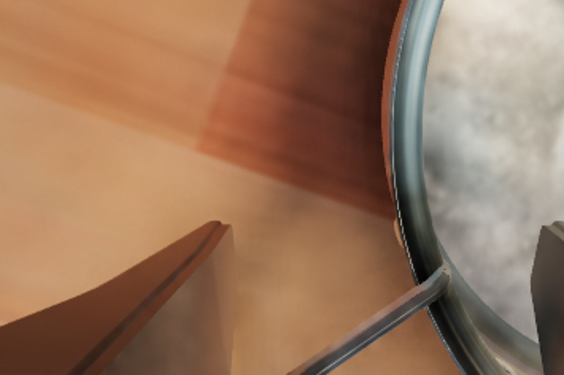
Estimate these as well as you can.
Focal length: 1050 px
Determine the left-right offset of point (483, 129) from the fingertips. Measure in centimetres.
1.5 cm to the right
Ignoring left-right and up-down, how far ahead of the fingers along the tool axis is point (483, 129), in centimetres?
about 2.9 cm
